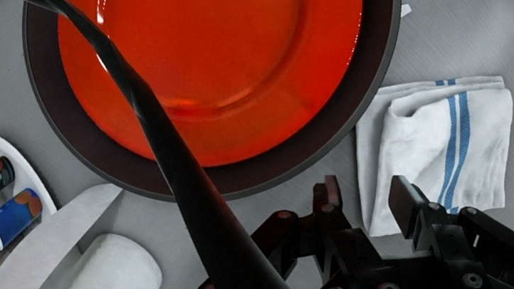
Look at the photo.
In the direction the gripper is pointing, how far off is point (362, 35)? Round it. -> 7 centimetres
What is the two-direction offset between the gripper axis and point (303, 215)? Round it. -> Left: 3 centimetres / down: 8 centimetres
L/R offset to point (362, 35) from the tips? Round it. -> Right: 1 centimetre
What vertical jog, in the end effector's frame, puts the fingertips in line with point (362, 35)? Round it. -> Up: 9 centimetres
